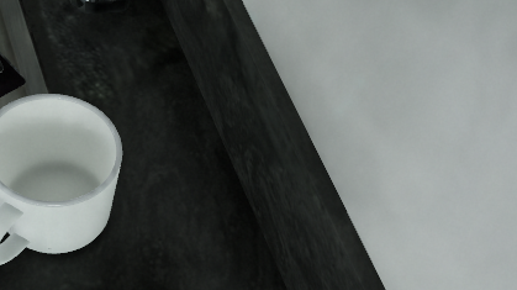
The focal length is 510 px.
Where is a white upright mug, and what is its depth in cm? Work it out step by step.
Pixel: (37, 165)
Edges: (45, 252), (53, 94)
Size in the image = √((53 − 45)² + (252 − 94)²) = 158 px
Physical size ≈ 10.8 cm
Depth = focal length × physical size ÷ size in the image = 510 × 10.8 ÷ 158 = 34.9 cm
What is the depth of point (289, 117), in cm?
36.5
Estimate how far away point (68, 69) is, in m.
0.439
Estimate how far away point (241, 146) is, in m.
0.429
